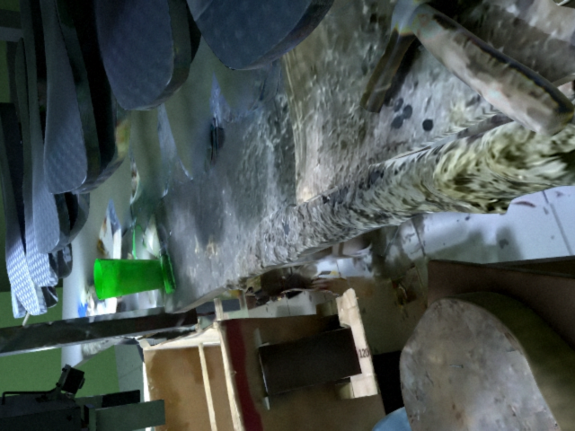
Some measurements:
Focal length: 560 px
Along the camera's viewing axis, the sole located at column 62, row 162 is 34.1 centimeters out.
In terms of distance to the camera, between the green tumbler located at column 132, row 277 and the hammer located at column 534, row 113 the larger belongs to the green tumbler.
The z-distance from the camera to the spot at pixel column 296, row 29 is 17.2 centimeters.
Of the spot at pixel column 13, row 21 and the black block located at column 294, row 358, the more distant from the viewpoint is the spot at pixel column 13, row 21.
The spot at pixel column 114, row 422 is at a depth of 54.9 centimeters.
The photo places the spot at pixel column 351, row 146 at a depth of 51.5 centimeters.
